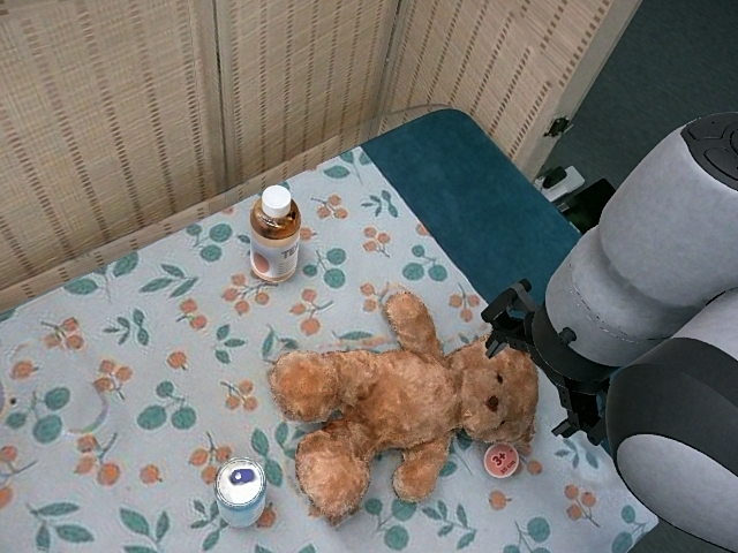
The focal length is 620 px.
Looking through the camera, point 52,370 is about 82.7 cm away.
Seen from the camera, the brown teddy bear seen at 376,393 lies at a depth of 80.0 cm.
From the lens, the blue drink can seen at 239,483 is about 67.3 cm away.
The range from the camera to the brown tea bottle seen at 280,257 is 87.1 cm.
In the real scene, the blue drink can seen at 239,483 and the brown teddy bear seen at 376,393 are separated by 20.9 cm, point to point.
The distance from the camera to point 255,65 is 100.7 cm.
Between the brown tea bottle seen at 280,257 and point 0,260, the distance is 52.6 cm.
